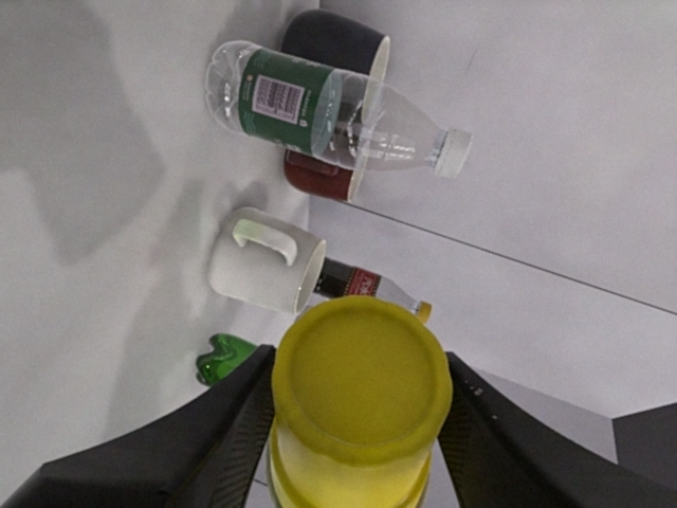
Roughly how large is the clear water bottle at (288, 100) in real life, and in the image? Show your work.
True span ~ 15.9 cm
Edge pixels: (206, 74), (441, 149)
Apparent span = sqrt((441 - 206)**2 + (149 - 74)**2) = 247 px
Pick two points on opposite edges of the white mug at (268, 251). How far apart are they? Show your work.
True span ~ 8.5 cm
Edge pixels: (249, 302), (280, 220)
Apparent span = sqrt((280 - 249)**2 + (302 - 220)**2) = 88 px
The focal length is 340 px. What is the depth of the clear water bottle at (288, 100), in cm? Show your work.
Depth = focal length * true span / apparent span = 340 * 15.9 / 247 = 21.9 cm
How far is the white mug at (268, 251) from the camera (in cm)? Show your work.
Depth = focal length * true span / apparent span = 340 * 8.5 / 88 = 32.8 cm
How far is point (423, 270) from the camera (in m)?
0.63
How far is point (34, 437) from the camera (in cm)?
19.0
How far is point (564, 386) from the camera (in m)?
0.78
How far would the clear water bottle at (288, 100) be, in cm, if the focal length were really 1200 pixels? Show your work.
Depth = focal length * true span / apparent span = 1200 * 15.9 / 247 = 77.2 cm
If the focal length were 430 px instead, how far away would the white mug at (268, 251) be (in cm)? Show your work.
Depth = focal length * true span / apparent span = 430 * 8.5 / 88 = 41.5 cm
